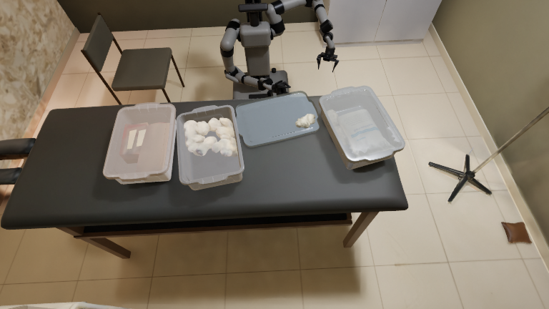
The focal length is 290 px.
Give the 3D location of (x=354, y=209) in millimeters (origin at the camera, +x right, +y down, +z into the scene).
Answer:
(351, 244, 1299)

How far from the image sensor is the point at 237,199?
1.295 meters

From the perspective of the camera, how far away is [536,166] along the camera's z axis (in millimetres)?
1920

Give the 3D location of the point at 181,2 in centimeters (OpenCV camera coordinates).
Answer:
(-93.2, -153.0, 297.1)

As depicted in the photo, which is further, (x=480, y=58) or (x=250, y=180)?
(x=480, y=58)

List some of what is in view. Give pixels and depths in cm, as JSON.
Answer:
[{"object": "dark chair", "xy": [129, 73], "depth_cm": 225.1}, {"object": "small open clear bin", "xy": [201, 169], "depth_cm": 137.1}, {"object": "brown small cushion", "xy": [517, 229], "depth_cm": 196.9}, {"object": "light blue plastic lid", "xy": [263, 114], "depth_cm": 153.1}]

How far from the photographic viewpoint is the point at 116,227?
1.517 metres

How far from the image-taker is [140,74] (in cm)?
224.4

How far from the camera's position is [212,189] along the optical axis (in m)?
1.322

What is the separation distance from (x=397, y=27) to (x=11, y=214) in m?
3.137

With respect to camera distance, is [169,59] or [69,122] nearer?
[69,122]

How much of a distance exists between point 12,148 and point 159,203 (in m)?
0.843

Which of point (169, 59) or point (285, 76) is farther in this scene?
point (285, 76)

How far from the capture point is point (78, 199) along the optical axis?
1311mm

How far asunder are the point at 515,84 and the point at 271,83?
5.567ft

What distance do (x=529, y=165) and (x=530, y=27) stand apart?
900 millimetres

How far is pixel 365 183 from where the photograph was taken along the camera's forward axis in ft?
4.327

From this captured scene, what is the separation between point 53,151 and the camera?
1.449 m
